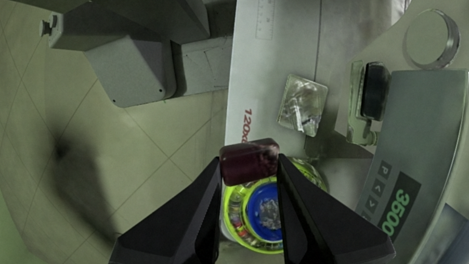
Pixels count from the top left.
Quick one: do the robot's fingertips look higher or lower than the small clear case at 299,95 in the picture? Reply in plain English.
In the picture, the robot's fingertips appear lower than the small clear case at 299,95.
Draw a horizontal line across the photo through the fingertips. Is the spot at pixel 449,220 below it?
Yes.
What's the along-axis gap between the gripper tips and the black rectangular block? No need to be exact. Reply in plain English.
Depth-wise, along the approach, the black rectangular block lies in front of the fingers by 0.05 metres.
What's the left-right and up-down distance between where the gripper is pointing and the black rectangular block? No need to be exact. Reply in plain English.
Along its own axes, the gripper should go toward the black rectangular block by 0.10 metres to the right and 0.02 metres up.
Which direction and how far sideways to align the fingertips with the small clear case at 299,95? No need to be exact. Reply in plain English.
Compared with the fingertips, the small clear case at 299,95 sits off to the side by 0.06 metres to the right.
